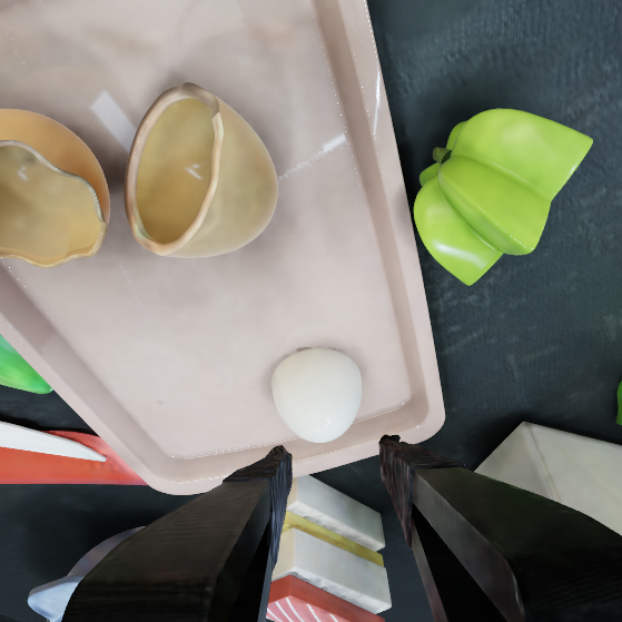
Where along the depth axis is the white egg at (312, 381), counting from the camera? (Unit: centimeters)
19.6
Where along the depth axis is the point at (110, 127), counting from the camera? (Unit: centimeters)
15.4
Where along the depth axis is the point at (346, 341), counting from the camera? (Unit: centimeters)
20.7
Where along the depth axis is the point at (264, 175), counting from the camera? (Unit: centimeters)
13.5
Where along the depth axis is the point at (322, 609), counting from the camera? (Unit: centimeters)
22.0
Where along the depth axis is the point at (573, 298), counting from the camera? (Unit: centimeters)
20.2
